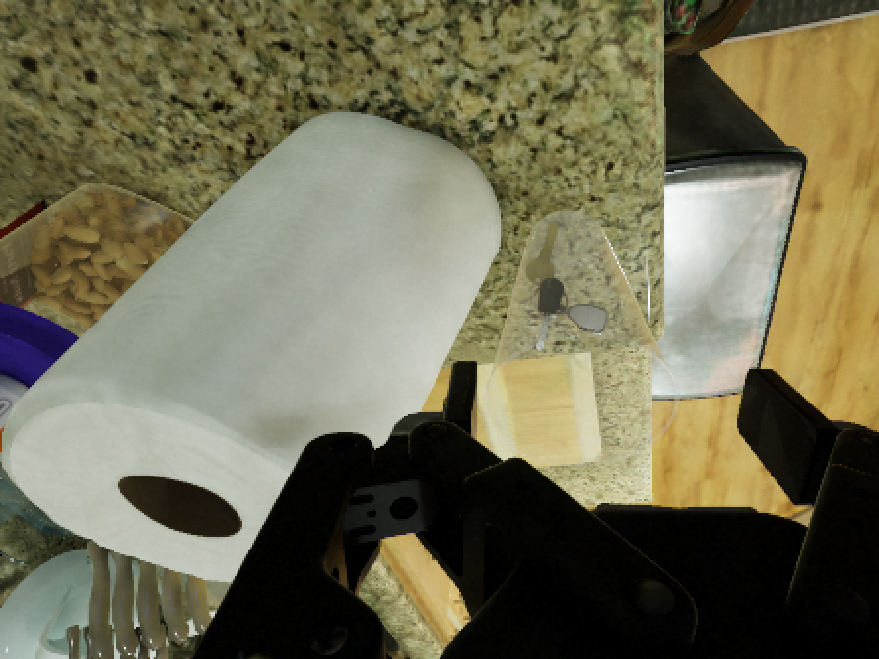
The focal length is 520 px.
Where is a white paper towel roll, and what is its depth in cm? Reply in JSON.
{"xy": [221, 367], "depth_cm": 19.2}
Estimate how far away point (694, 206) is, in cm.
74.9
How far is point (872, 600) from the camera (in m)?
0.07
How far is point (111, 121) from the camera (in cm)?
39.6
